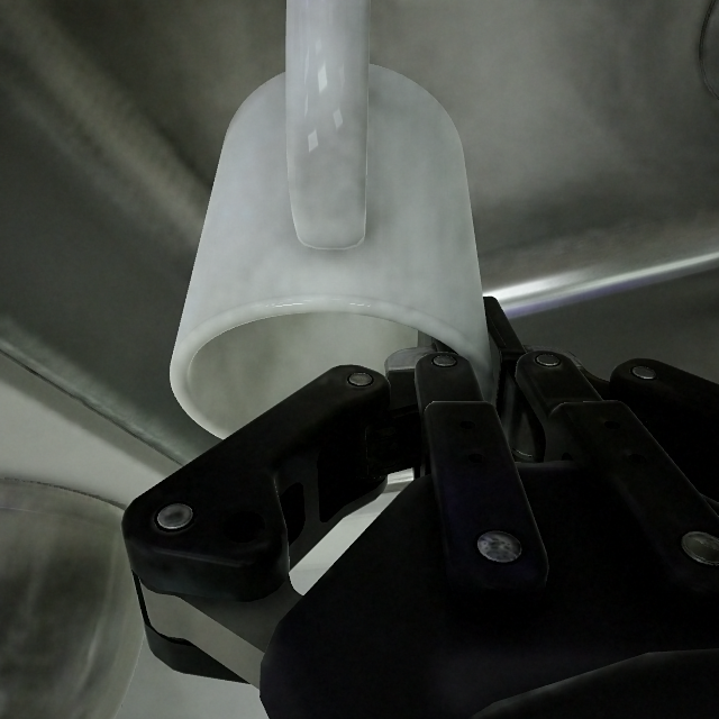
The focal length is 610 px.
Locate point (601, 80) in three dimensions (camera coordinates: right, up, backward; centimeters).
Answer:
(11.5, 13.3, -29.0)

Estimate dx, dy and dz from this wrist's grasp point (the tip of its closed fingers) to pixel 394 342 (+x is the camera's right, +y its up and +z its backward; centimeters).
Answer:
(-1.6, -0.3, -2.0)

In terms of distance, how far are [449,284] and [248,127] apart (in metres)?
0.071

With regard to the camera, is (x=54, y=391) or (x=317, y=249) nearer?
(x=317, y=249)

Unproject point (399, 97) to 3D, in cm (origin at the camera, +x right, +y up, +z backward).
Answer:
(1.0, 6.8, -15.8)

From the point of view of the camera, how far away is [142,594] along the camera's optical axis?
0.093 m

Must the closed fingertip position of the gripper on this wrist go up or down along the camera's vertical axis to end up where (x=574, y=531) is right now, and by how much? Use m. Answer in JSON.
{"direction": "down", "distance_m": 0.033}

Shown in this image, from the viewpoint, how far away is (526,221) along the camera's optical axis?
0.363 metres

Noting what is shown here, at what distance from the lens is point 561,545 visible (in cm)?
8.4

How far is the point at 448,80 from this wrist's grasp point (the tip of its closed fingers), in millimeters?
170

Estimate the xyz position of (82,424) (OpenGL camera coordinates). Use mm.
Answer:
(-132, -31, -291)

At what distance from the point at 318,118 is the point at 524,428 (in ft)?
0.247

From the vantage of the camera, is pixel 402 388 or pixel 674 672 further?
pixel 402 388

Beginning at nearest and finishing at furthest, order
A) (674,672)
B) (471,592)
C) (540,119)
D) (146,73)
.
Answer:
1. (674,672)
2. (471,592)
3. (146,73)
4. (540,119)

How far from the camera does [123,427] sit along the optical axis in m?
0.314

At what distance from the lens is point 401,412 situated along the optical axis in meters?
0.122

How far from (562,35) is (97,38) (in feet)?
0.680

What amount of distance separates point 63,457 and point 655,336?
0.332m

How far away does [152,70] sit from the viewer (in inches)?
11.17

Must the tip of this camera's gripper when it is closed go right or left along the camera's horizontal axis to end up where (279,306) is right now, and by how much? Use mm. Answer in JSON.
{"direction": "left", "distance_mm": 42}

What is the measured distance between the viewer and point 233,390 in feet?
0.555

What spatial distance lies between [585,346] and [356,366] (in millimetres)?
276

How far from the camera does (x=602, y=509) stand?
0.297 feet

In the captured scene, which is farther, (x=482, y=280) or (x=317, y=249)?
(x=482, y=280)

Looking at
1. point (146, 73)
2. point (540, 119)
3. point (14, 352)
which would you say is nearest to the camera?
point (14, 352)

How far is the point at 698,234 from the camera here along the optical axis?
359mm

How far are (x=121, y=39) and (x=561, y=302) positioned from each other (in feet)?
0.924
